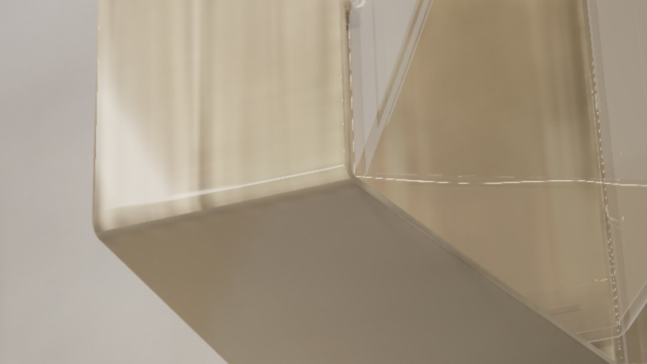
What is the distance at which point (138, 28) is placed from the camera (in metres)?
0.53

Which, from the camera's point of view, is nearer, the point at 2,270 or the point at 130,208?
the point at 130,208

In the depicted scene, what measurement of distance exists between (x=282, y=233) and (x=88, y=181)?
1.108ft

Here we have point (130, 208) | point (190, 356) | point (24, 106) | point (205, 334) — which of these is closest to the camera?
point (130, 208)

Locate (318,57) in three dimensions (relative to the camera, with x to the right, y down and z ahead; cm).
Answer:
(-0.1, -2.9, 50.8)

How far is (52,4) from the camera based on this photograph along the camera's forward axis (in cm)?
88.8

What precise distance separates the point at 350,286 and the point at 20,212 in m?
0.33

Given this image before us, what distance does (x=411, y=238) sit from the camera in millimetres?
515

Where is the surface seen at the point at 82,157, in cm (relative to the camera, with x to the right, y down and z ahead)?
(-9.2, -1.0, 84.6)

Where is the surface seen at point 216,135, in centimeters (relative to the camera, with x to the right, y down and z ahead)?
(-2.5, -1.1, 50.9)

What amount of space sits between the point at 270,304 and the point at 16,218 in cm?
31.9

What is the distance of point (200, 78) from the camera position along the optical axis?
518mm

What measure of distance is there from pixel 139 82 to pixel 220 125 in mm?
27

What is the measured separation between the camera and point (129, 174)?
513mm

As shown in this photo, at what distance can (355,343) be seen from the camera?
564 millimetres

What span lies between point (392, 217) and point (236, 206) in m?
0.04

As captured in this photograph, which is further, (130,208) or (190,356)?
(190,356)

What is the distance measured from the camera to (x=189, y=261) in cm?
52.3

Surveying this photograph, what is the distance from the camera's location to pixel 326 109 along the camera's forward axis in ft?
1.64

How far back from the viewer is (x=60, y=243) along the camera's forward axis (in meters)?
0.83

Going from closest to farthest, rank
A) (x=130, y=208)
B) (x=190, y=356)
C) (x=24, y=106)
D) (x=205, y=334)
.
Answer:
(x=130, y=208) < (x=205, y=334) < (x=190, y=356) < (x=24, y=106)

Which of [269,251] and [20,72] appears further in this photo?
[20,72]
